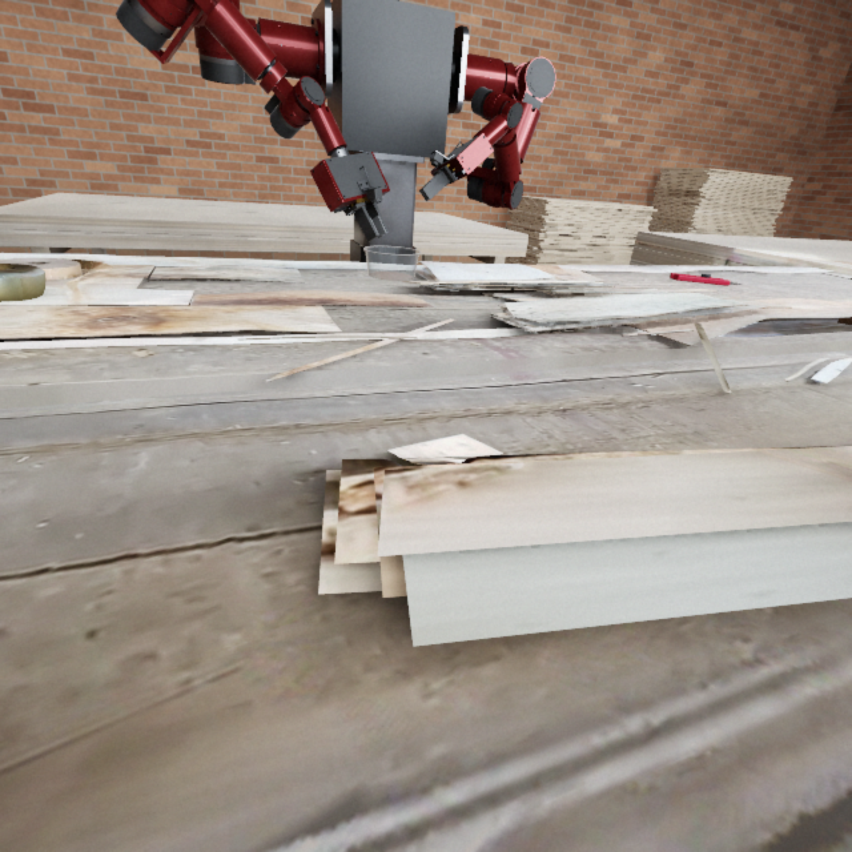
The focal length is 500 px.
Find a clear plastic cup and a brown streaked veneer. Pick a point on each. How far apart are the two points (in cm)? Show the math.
Clear plastic cup: pixel (396, 266), depth ≈ 106.7 cm
Brown streaked veneer: pixel (288, 298), depth ≈ 82.1 cm
Offset in the image plane ≈ 21.0 cm
Depth offset = 106.7 - 82.1 = 24.6 cm
Distance = √(offset in the image plane² + depth offset²) = √(21.0² + 24.6²) = 32.3 cm
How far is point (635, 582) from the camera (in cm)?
24.6
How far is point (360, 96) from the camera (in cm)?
121.9
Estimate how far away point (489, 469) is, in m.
0.317
